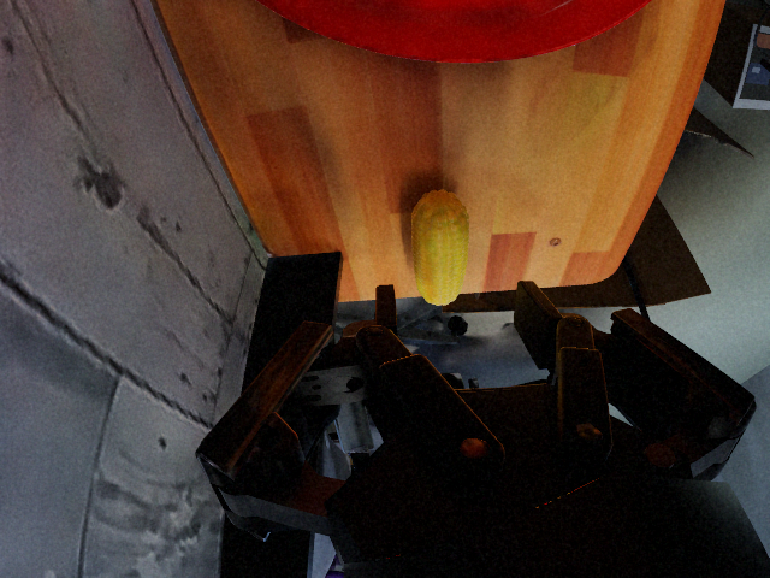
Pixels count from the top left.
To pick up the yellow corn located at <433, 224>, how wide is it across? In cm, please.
About 3.0 centimeters
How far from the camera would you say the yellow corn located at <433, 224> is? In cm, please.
About 18.8 centimeters
